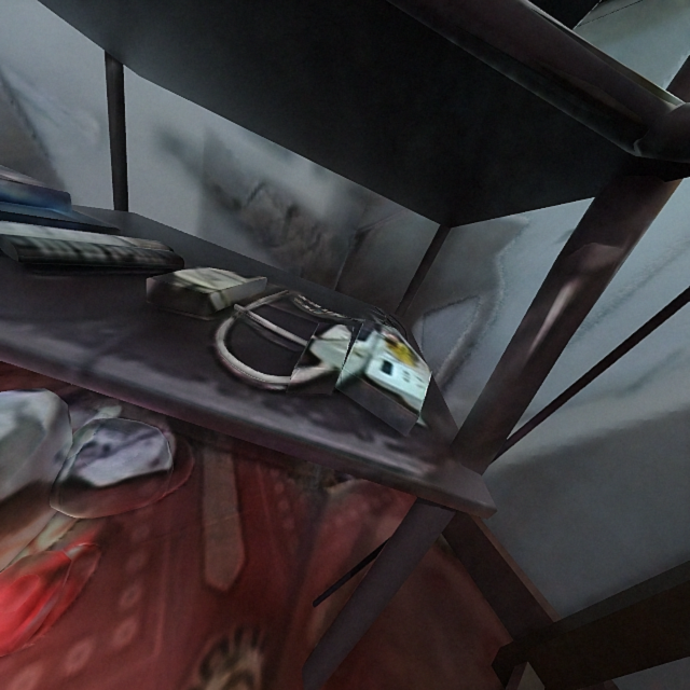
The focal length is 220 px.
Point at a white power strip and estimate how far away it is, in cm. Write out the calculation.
Location: (369, 369)
Edges: (351, 348), (423, 398)
Apparent size = √((423 - 351)² + (398 - 348)²) = 88 px
Physical size ≈ 9.0 cm
Depth = focal length · physical size / apparent size = 220 · 9.0 / 88 = 22.5 cm
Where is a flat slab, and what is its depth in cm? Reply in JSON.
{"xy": [99, 237], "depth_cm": 26.0}
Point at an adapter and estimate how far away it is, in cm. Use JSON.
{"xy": [209, 286], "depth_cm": 23.6}
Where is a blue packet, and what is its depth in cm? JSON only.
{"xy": [17, 193], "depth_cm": 24.7}
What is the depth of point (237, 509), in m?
0.440
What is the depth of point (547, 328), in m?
0.153
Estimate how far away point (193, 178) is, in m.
0.664
